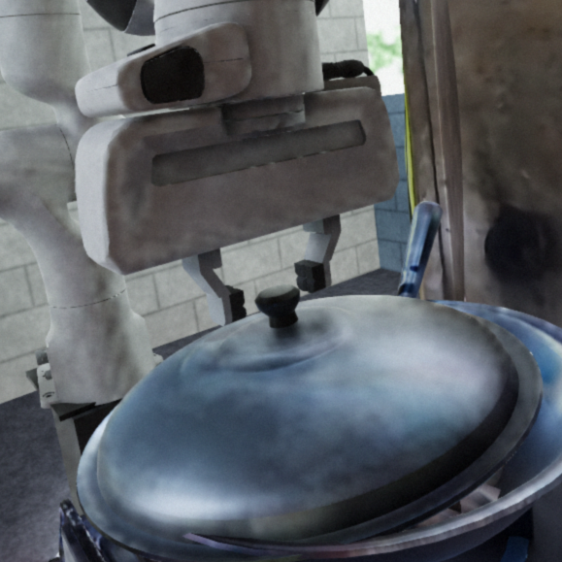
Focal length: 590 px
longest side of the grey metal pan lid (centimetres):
26.3
